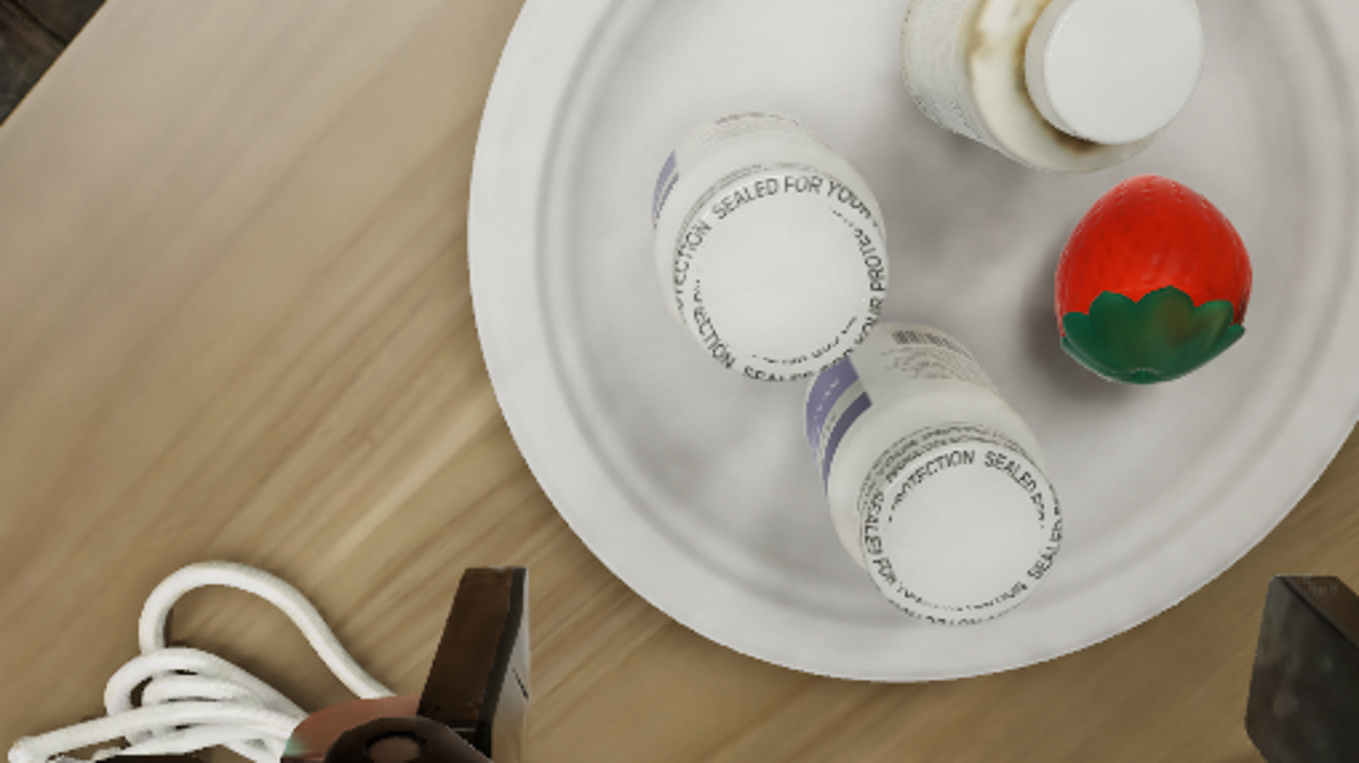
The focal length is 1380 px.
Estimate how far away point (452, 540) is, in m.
0.363
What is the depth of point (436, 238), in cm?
33.5
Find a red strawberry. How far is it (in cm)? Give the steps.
Location: (1154, 268)
Opposite edges: (1153, 174), (1153, 383)
Size in the image = 383 - 174 = 209 px
Physical size ~ 4.7 cm
Depth = focal length * physical size / size in the image = 1380 * 4.7 / 209 = 31.0 cm
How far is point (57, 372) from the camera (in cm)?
34.6
